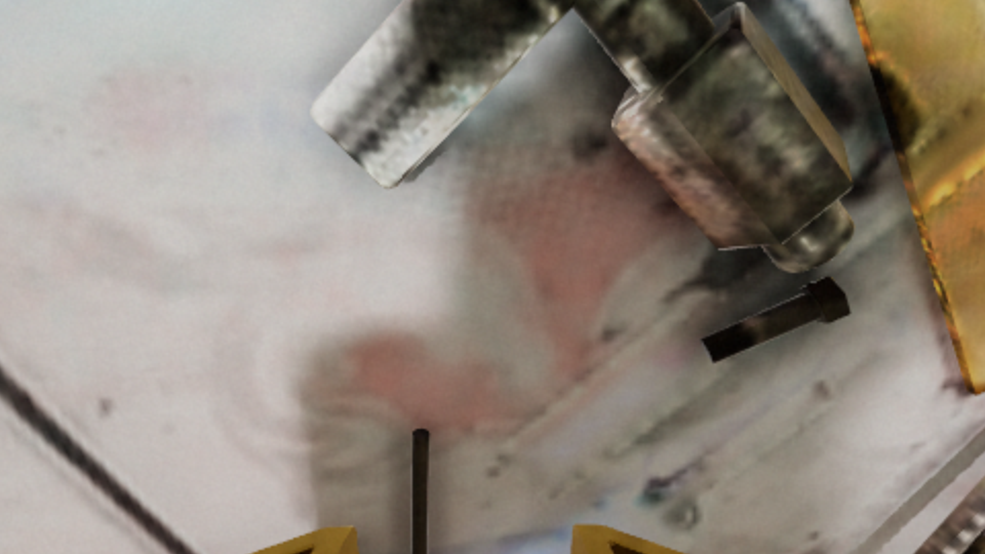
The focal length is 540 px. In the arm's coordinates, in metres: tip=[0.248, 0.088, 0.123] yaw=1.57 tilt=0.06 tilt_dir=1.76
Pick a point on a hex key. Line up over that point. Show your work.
Hex key: at (417, 466)
Where the gripper would land: (462, 440)
Offset right in the picture: about -0.009 m
Offset up in the picture: about -0.004 m
Picture right, in the arm's axes = (cos(yaw), sin(yaw)) = (cos(1.57), sin(1.57)) = (0.001, 1.000)
Picture up, in the arm's axes = (-sin(yaw), cos(yaw)) = (-1.000, 0.001)
Move = offset right * picture right + offset up * picture up = -0.009 * (0.001, 1.000) + (-0.004) * (-1.000, 0.001) = (0.004, -0.009) m
Target = tip + move = (0.248, 0.088) + (0.004, -0.009) = (0.252, 0.079) m
Length of the move = sqrt(0.004^2 + (-0.009)^2) = 0.010 m
Lined up to begin with (within 0.02 m)? 0.010 < 0.02, so yes
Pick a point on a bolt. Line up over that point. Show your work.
Bolt: at (821, 310)
Where the gripper would land: (462, 440)
Offset right in the picture: about 0.070 m
Offset up in the picture: about 0.033 m
Picture right, in the arm's axes = (cos(yaw), sin(yaw)) = (cos(1.57), sin(1.57)) = (0.001, 1.000)
Picture up, in the arm's axes = (-sin(yaw), cos(yaw)) = (-1.000, 0.001)
Move = offset right * picture right + offset up * picture up = 0.070 * (0.001, 1.000) + 0.033 * (-1.000, 0.001) = (-0.033, 0.070) m
Target = tip + move = (0.248, 0.088) + (-0.033, 0.070) = (0.215, 0.158) m
Length of the move = sqrt((-0.033)^2 + 0.070^2) = 0.077 m
Lined up to begin with (within 0.02 m)? 0.077 >= 0.02, so no
